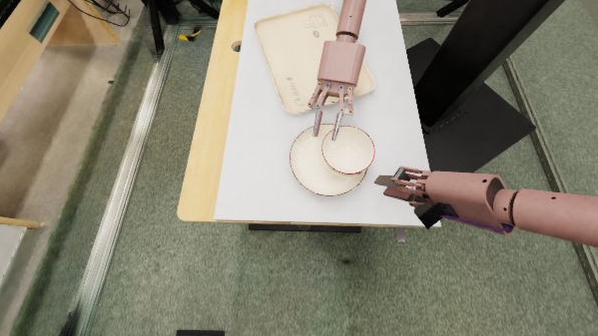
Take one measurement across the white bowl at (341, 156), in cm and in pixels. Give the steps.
Physical size ≈ 11.9 cm
Edges: (323, 160), (373, 141)
Size in pixels = √((373 − 323)² + (160 − 141)²) = 53 px
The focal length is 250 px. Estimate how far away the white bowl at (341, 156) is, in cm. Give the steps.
Distance from the camera = focal length × physical size ÷ size in pixels = 250 × 11.9 ÷ 53 = 56.1 cm
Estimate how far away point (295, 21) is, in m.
0.81
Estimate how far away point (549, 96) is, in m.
1.40
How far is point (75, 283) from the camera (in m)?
1.07
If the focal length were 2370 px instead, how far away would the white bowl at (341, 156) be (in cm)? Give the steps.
Distance from the camera = focal length × physical size ÷ size in pixels = 2370 × 11.9 ÷ 53 = 532.1 cm
